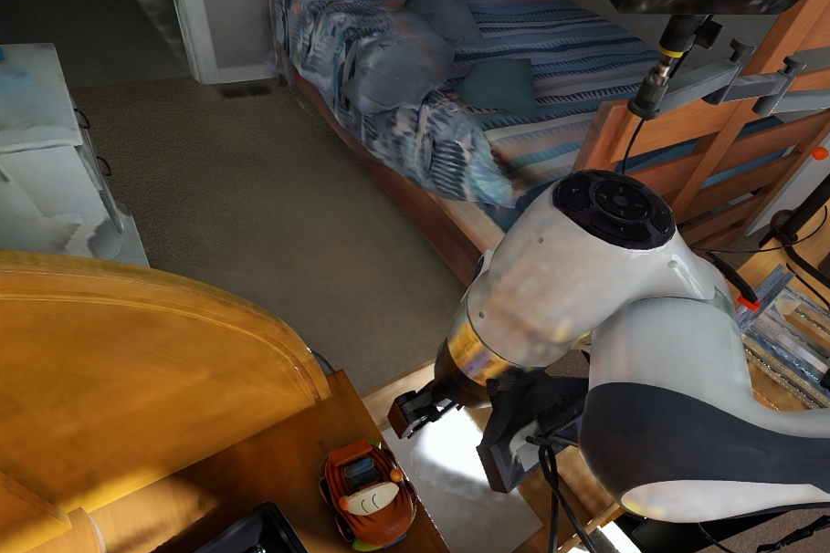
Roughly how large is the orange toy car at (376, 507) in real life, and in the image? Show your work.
Real span ≈ 11.6 cm
Edges: (344, 444), (394, 542)
Span in the image = √((394 − 344)² + (542 − 444)²) = 110 px
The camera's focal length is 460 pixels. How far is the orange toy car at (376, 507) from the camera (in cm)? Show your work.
Depth = focal length × real span ÷ span in the image = 460 × 11.6 ÷ 110 = 48.5 cm
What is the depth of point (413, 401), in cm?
41.7
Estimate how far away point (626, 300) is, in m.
0.288
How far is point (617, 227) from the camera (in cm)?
24.5
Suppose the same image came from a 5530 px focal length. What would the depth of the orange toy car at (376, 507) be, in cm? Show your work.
Depth = focal length × real span ÷ span in the image = 5530 × 11.6 ÷ 110 = 583.2 cm
